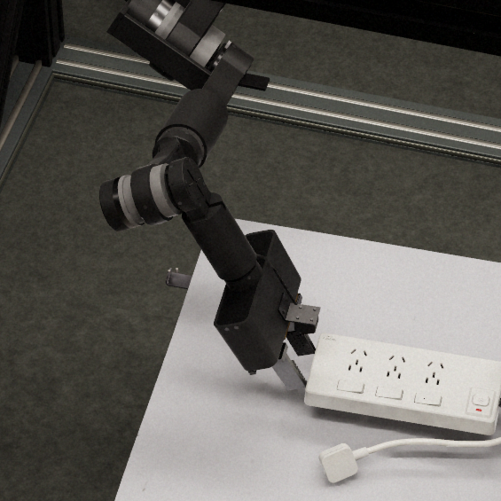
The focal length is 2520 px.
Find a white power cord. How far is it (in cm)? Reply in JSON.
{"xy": [339, 463], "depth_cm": 281.3}
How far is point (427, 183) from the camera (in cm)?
407.4
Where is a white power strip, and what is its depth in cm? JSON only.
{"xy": [375, 377], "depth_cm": 285.1}
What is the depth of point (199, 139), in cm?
278.9
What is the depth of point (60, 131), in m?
4.106
